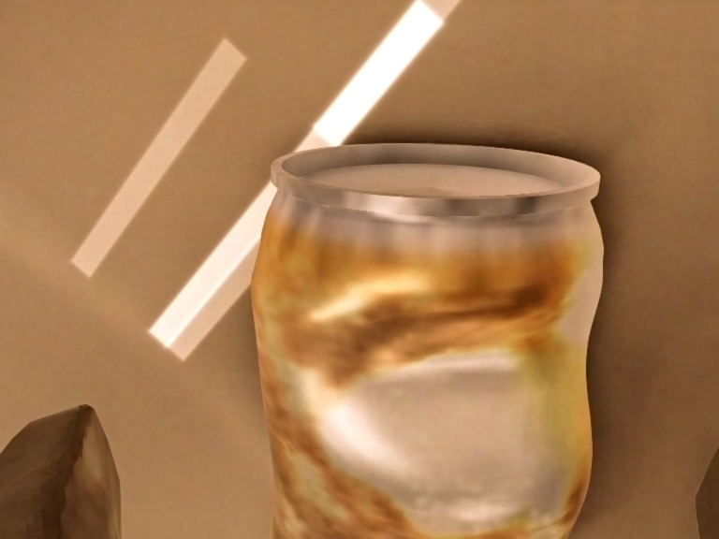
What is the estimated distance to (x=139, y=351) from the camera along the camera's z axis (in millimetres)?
174

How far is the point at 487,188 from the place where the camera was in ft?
0.359

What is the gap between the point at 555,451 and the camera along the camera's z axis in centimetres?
10.1

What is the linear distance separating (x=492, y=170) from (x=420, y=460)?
61mm

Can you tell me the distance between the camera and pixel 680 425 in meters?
0.146

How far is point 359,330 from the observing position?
0.091 meters

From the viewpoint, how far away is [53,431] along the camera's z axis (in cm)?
9.6

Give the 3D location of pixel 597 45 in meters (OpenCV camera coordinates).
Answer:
(0.048, -0.045, 0.125)

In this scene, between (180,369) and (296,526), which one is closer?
(296,526)

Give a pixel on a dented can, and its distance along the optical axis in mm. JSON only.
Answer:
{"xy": [491, 292], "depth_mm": 85}

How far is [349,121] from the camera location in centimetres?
14.1

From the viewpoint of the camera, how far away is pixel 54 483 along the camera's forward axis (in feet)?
0.272

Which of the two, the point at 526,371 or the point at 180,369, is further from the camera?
the point at 180,369

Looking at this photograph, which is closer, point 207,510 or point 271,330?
point 271,330

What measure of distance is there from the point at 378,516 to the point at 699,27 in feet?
0.358

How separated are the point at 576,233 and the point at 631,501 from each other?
0.096 meters

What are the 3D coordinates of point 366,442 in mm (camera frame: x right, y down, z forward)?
(1, 27, 96)
